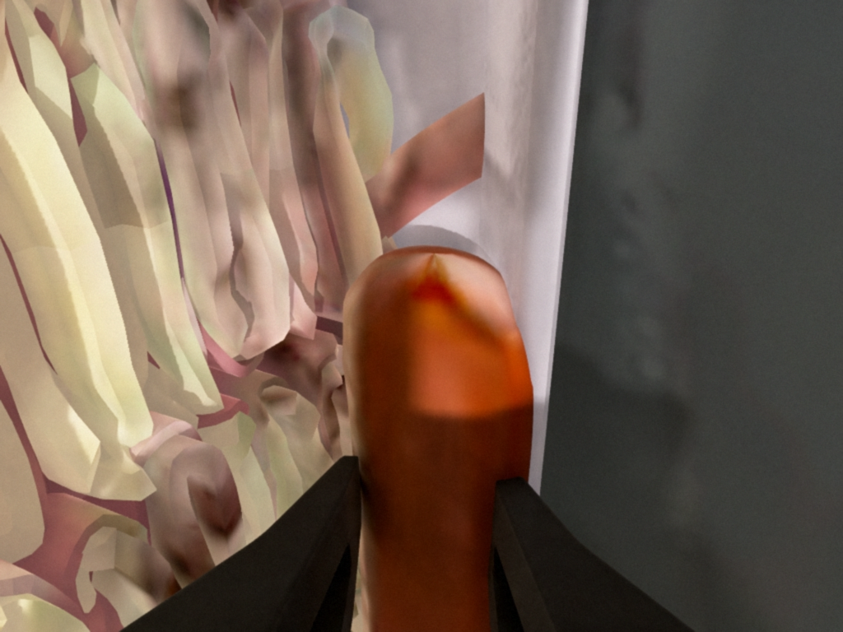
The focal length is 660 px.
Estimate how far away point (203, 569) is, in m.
0.085
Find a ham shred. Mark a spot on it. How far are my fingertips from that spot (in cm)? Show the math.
Where the fingertips would meet: pixel (423, 485), depth ≈ 11.5 cm
Ham shred: pixel (402, 179), depth ≈ 11.1 cm
Forward = object depth − fingertip depth = 11.1 − 11.5 = -0.4 cm
Right of the fingertips ≈ -0.4 cm
Down from the fingertips ≈ -5.3 cm
Straight-line distance = √(forward² + right² + down²) = √((-0.4)² + (-0.4)² + (-5.3)²) = 5.3 cm
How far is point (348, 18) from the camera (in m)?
0.103
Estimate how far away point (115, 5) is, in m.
0.074
